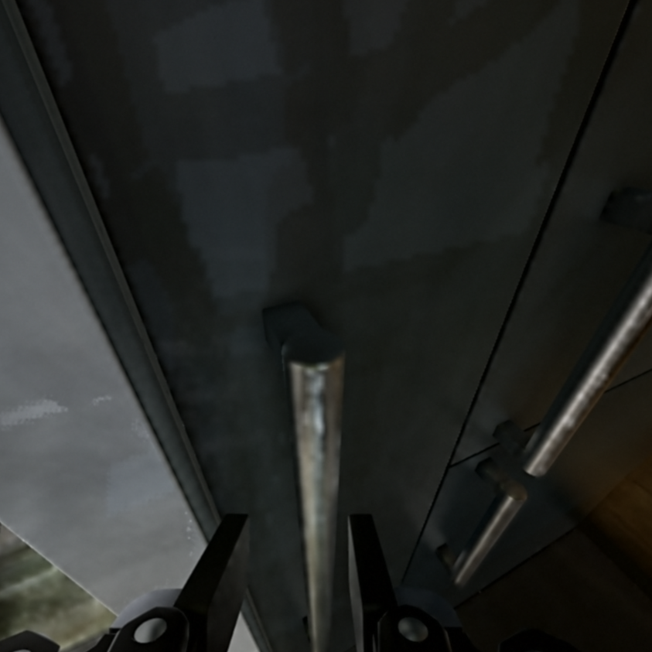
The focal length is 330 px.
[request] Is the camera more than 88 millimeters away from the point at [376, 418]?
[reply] Yep.
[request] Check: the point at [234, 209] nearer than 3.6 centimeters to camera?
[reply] Nope.
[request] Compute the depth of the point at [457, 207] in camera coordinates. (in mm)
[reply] 112 millimeters.
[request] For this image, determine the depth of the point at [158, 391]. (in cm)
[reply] 10.5 centimeters.
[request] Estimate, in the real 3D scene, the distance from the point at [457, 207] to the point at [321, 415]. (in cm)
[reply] 8.1 centimeters.
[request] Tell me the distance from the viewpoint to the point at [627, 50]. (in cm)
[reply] 10.7 centimeters.
